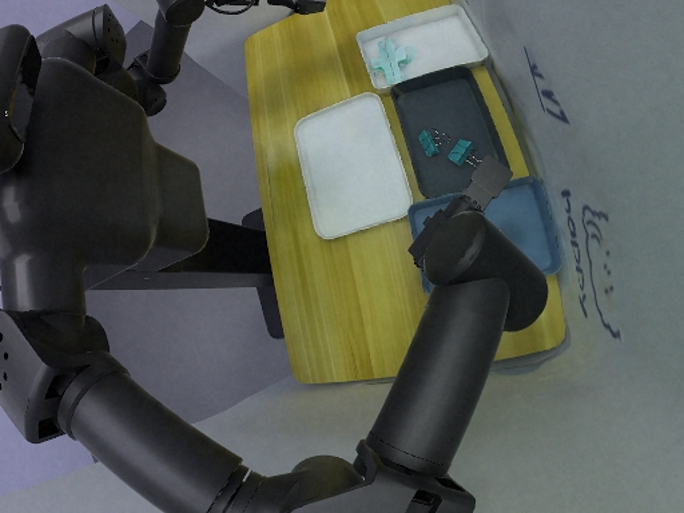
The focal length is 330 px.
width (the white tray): 22.1 cm
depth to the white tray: 69.7 cm
